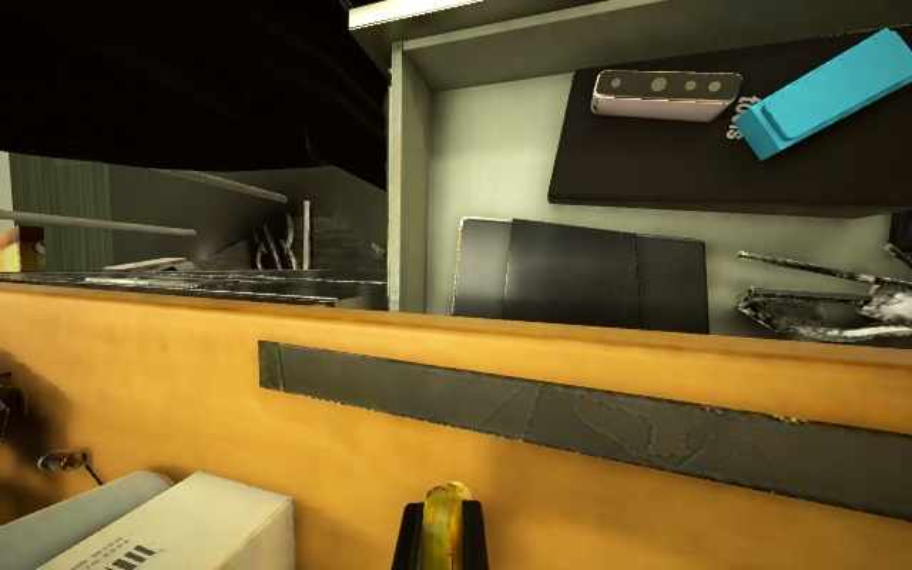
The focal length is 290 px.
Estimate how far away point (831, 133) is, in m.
0.18
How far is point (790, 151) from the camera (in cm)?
18.5
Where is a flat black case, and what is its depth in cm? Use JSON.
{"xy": [726, 208], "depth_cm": 21.1}
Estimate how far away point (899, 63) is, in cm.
15.1
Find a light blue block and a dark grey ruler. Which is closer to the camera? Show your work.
Light blue block: at (824, 104), depth ≈ 16.2 cm
Dark grey ruler: at (567, 419), depth ≈ 11.4 cm
Compare the depths: 11.4 < 16.2
Closer: dark grey ruler
